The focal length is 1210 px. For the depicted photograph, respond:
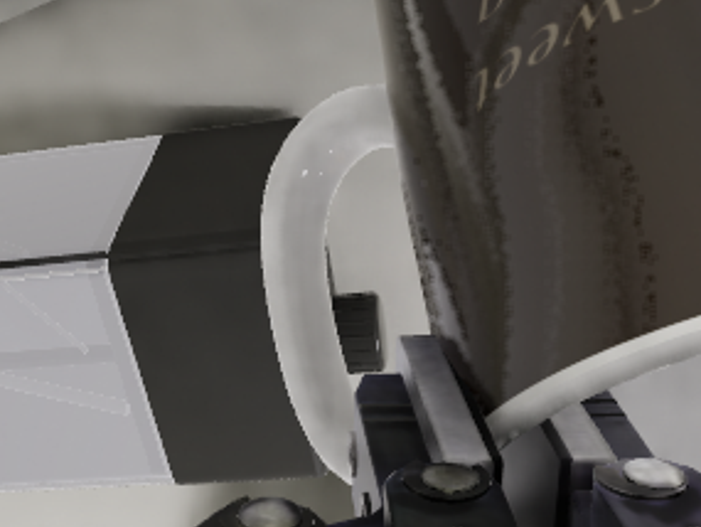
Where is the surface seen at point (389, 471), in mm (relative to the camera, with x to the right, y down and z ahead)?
(4, 23, 135)

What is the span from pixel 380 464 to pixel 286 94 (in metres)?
0.262

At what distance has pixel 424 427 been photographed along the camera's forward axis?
0.469 feet

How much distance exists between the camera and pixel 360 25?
1.229 feet

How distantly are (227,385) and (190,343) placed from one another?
0.68 inches

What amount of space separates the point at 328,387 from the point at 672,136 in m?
0.092

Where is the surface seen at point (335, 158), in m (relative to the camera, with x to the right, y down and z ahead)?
(-0.003, -0.020, 0.228)

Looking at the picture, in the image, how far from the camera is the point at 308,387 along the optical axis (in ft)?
0.681

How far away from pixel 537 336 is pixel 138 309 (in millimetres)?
206

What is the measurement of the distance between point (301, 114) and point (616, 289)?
0.266 m

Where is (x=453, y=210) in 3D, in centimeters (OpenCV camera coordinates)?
(1.3, -0.7, 15.5)

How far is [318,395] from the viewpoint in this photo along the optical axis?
0.680ft

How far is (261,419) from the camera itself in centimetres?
34.7

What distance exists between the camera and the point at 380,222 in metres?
0.403

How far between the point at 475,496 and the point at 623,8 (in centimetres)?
5.9

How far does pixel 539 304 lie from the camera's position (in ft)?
0.451

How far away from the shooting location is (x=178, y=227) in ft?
1.073

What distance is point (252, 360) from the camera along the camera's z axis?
335mm
